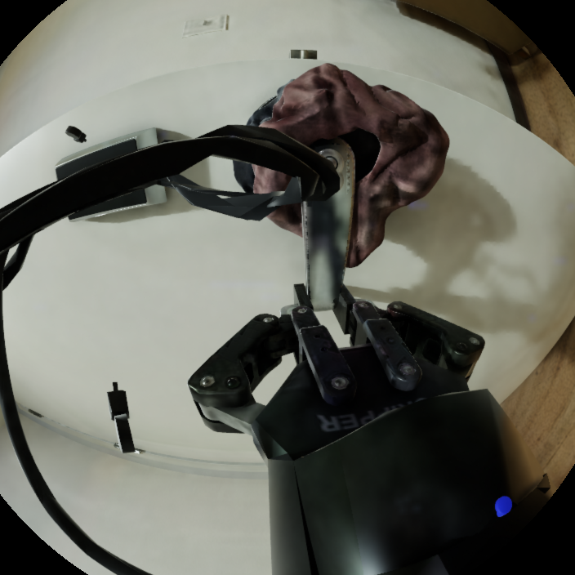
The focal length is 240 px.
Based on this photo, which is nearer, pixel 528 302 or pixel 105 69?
pixel 528 302

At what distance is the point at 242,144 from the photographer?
0.033 meters

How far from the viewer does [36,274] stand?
183 millimetres

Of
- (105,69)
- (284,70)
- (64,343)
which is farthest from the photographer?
(105,69)

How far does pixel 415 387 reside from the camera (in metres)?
0.071

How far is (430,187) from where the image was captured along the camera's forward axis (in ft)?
0.332

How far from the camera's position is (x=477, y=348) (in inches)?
3.24

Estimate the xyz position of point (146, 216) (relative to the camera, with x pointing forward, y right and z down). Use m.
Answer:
(0.167, -0.114, -0.057)

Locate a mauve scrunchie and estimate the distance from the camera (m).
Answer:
(411, 127), 0.072 m

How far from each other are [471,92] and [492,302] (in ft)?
2.295

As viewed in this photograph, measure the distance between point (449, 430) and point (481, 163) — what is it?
0.237 m

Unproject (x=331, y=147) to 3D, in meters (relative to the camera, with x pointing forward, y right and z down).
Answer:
(0.095, 0.020, -0.063)

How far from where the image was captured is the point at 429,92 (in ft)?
0.389

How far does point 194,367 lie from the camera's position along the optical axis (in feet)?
0.951

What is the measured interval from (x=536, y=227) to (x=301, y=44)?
632 mm

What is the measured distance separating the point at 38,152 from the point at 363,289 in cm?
34.7

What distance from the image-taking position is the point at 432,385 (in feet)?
0.236

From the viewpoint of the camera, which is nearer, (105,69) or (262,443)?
(262,443)
